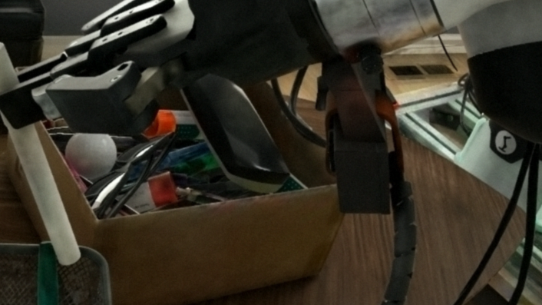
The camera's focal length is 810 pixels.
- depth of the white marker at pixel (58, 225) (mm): 479
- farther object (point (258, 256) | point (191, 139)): point (191, 139)
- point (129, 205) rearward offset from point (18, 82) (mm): 226
